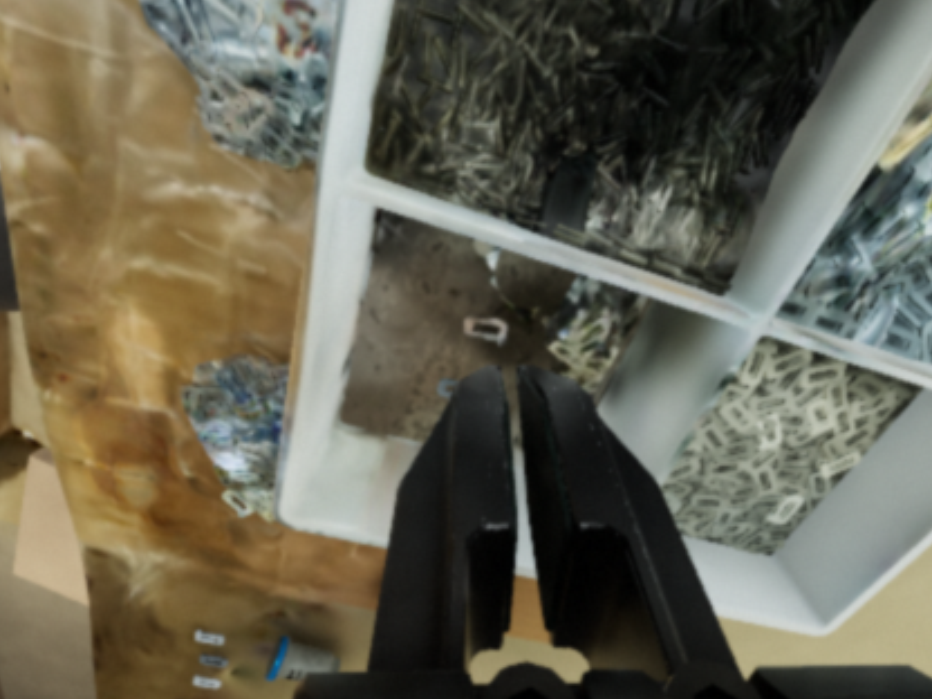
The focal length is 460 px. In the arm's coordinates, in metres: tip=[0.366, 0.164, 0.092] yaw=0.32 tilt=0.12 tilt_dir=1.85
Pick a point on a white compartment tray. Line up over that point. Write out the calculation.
White compartment tray: at (393, 285)
Spot straight below the gripper: (502, 338)
Error right in the image ≈ -0.029 m
Error up in the image ≈ 0.011 m
Image right, in the arm's axes = (cos(yaw), sin(yaw)) = (cos(0.32), sin(0.32)) = (0.949, 0.315)
Image up, in the arm's axes = (-sin(yaw), cos(yaw)) = (-0.315, 0.949)
Move = error right × image right + error up × image up = -0.029 × (0.949, 0.315) + 0.011 × (-0.315, 0.949) = (-0.031, 0.001) m
Goal = tip + move = (0.366, 0.164) + (-0.031, 0.001) = (0.335, 0.165) m
Distance to move = √((-0.031)² + 0.001²) = 0.031 m
Already lined up (within 0.02 m)? 0.031 ≥ 0.02, so no
